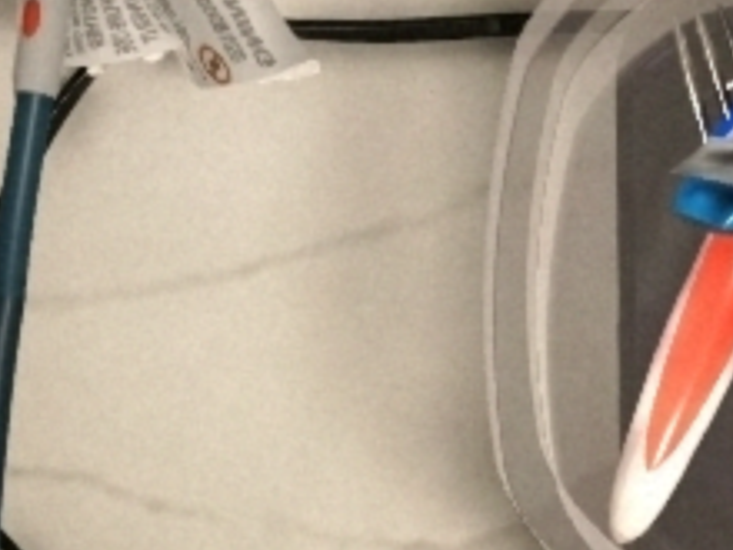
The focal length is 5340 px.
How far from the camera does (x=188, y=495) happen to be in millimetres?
1409

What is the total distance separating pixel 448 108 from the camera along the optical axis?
143.5 centimetres

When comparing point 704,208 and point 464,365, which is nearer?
point 704,208

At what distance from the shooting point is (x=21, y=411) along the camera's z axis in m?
1.421

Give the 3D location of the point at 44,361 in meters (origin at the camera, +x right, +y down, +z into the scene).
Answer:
(-0.086, 0.023, 1.425)

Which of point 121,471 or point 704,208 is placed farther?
point 121,471

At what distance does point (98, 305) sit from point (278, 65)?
100 mm

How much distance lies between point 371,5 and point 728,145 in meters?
0.348

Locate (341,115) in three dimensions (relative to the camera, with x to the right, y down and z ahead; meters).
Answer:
(-0.007, -0.043, 1.438)

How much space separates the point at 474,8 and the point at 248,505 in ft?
0.494

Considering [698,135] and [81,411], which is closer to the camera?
[698,135]

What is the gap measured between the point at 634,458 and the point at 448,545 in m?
0.279

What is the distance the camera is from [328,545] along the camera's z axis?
140.0 centimetres

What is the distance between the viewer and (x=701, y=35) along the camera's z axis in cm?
114.8

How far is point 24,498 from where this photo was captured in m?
1.413

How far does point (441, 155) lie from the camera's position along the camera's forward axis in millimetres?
1431

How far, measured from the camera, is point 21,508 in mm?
1412
